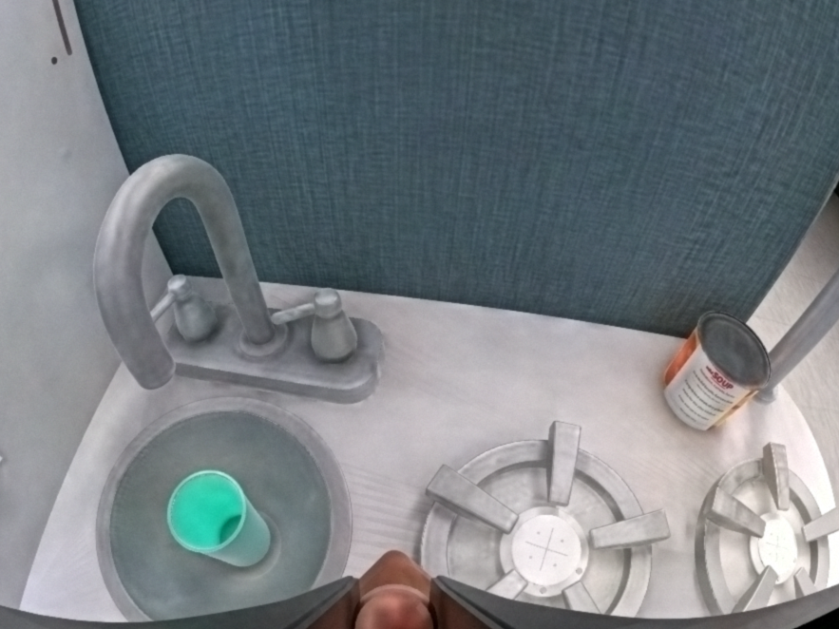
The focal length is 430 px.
Reaching the tap handle located at column 326, row 341 means the fingers travel 3.8 cm left, 0.3 cm up and 17.3 cm forward.
The in-plane displacement between the gripper axis and the spout located at column 208, row 188 amounts to 8.0 cm left and 9.0 cm up.
The horizontal offset in the image from the tool tip to the green cup located at column 209, row 499 is 11.4 cm left.
The axial distance from the jaws to the green cup located at column 209, row 499 is 13.9 cm.
The food can located at column 712, row 396 is positioned to the gripper's right.
Measured from the camera, the food can located at column 712, row 396 is 21.7 cm away.
